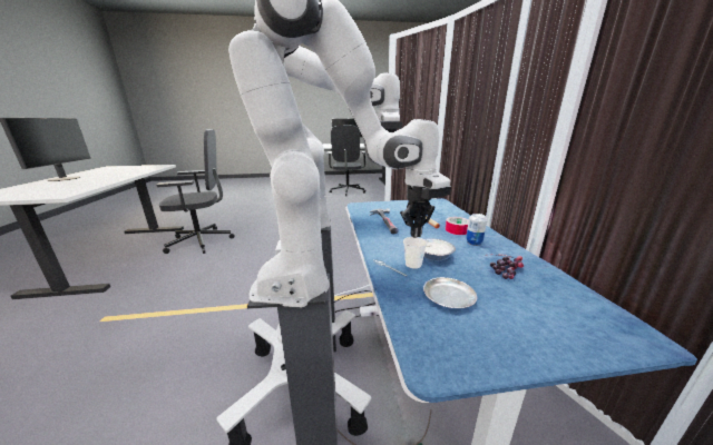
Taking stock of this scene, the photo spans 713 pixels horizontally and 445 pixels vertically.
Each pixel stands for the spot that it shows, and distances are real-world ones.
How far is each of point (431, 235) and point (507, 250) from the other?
283 millimetres

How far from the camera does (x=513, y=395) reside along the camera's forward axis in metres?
0.67

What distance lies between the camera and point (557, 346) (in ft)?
1.87

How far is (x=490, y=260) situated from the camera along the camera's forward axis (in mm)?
918

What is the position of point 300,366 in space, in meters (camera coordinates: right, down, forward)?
(-0.170, 0.435, 0.803)

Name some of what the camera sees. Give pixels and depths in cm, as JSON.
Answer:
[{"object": "silver metal plate", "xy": [442, 292], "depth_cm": 75.3}, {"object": "metal bowl", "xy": [429, 240], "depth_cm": 99.8}, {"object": "dark red grapes", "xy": [518, 264], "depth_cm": 84.4}]

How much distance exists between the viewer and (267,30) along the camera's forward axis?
20.62 inches

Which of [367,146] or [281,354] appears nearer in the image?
[367,146]

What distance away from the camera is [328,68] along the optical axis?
610 millimetres

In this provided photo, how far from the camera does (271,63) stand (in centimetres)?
53.9

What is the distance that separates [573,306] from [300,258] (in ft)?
2.36

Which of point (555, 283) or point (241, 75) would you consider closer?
point (241, 75)

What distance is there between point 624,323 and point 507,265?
0.997 ft

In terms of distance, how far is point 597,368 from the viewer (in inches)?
20.40

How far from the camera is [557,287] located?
0.77m

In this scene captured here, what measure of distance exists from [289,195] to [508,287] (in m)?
0.67

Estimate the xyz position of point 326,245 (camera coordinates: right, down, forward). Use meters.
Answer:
(-0.135, 0.104, 1.217)

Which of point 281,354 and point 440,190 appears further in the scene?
point 281,354
